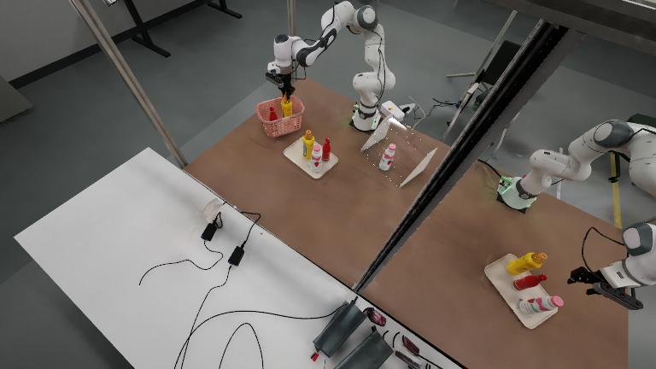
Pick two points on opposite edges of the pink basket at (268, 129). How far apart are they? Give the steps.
Physical span ≈ 23.3 cm
Edges: (276, 98), (287, 133)
Span in the image = √((287 - 276)² + (133 - 98)²) = 37 px
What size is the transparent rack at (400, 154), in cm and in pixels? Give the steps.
Physical span ≈ 38.2 cm
Edges: (373, 132), (422, 170)
Span in the image = √((422 - 373)² + (170 - 132)²) = 62 px
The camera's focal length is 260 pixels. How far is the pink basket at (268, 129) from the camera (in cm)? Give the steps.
Distance from the camera = focal length · physical span / span in the image = 260 · 23.3 / 37 = 163.7 cm
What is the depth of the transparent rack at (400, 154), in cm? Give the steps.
Distance from the camera = focal length · physical span / span in the image = 260 · 38.2 / 62 = 160.2 cm
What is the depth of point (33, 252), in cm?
123.6
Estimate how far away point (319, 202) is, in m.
1.490
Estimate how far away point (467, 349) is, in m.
1.141
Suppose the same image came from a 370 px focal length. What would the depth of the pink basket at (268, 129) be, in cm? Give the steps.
Distance from the camera = focal length · physical span / span in the image = 370 · 23.3 / 37 = 233.0 cm
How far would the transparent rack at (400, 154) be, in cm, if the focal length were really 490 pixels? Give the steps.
Distance from the camera = focal length · physical span / span in the image = 490 · 38.2 / 62 = 301.9 cm
